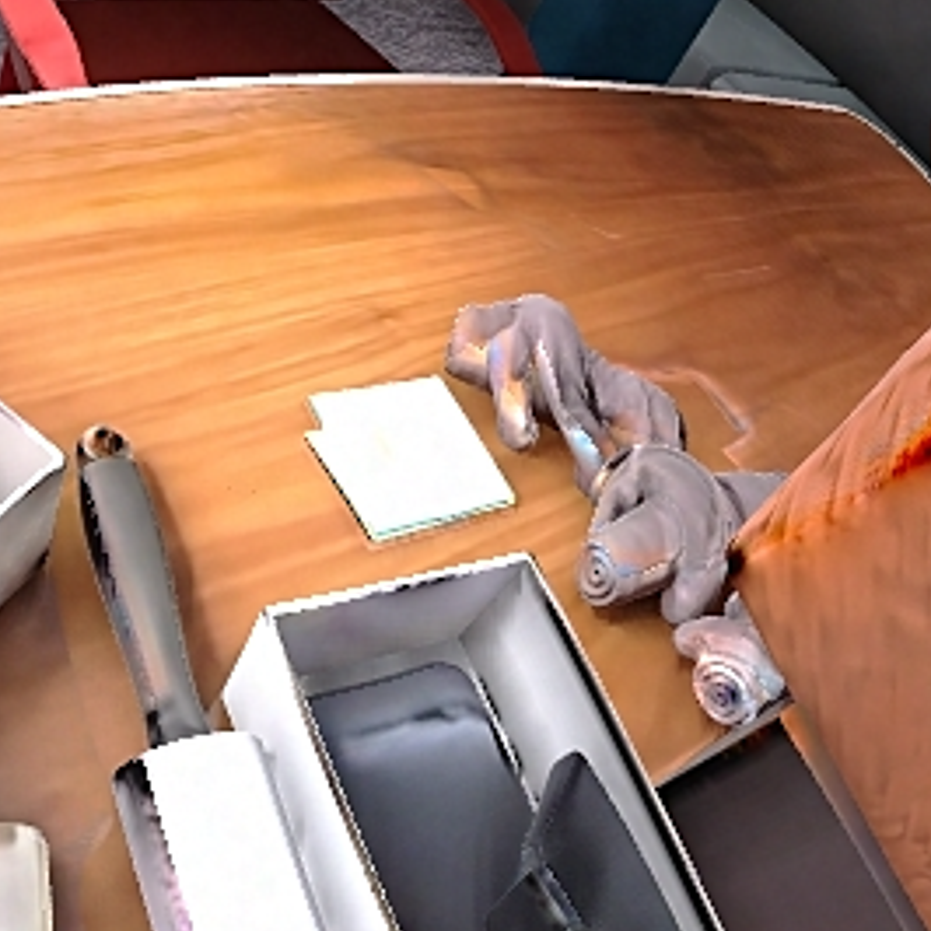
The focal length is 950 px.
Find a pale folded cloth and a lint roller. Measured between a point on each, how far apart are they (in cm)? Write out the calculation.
Pale folded cloth: at (400, 488), depth ~ 35.8 cm
Lint roller: at (222, 841), depth ~ 22.3 cm
Offset in the image plane ~ 10.1 cm
Depth offset = 35.8 - 22.3 = 13.5 cm
Distance = sqrt(offset in the image plane**2 + depth offset**2) = sqrt(10.1**2 + 13.5**2) = 16.9 cm
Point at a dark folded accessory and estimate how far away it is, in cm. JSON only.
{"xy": [582, 862], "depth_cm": 24.6}
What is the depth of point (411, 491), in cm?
35.9
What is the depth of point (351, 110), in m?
0.51
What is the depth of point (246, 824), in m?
0.23
